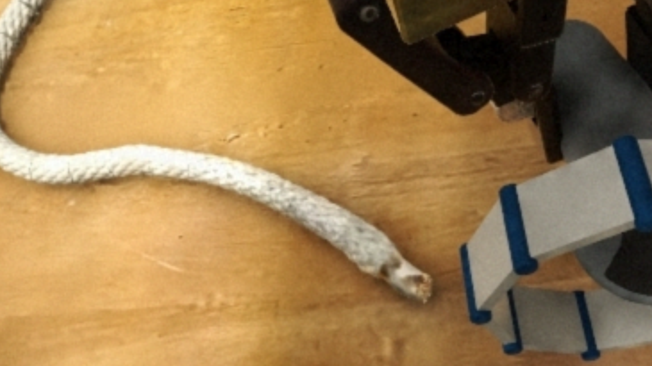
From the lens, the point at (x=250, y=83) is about 43.9 cm away.
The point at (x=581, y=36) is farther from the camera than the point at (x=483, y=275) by 5.2 cm.
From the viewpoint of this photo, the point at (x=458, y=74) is 19.5 cm away.
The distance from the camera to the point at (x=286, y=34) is 44.6 cm.
